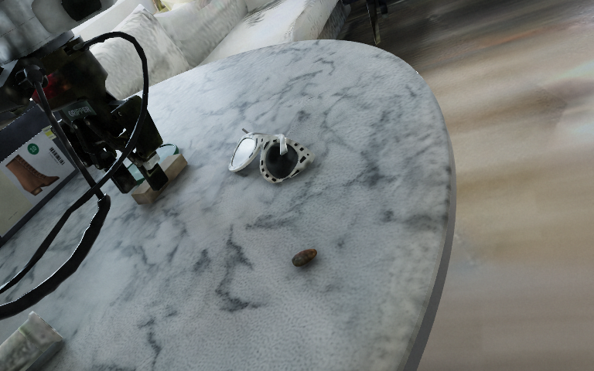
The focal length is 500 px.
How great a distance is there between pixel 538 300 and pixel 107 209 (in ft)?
3.381

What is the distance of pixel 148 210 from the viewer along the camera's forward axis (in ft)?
1.807

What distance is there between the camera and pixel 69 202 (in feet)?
2.257

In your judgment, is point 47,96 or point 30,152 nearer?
point 47,96

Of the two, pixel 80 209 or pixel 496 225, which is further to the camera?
pixel 496 225

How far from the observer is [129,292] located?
0.434m

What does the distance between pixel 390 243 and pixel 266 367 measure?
0.115 m

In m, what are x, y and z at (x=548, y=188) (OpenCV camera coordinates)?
(0.689, 0.007, 1.357)

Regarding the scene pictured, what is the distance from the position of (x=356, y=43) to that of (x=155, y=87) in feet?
1.599

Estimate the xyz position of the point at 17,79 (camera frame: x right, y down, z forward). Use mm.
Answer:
(-214, -81, 379)

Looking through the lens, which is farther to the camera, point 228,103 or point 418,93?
point 228,103

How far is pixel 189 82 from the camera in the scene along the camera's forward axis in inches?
36.09

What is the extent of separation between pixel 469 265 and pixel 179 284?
1.019 m

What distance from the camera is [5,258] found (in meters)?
0.626

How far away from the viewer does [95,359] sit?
381 mm

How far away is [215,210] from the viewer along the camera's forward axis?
0.483m

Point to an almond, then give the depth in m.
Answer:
[300,260], 0.354 m

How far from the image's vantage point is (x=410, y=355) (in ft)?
0.881
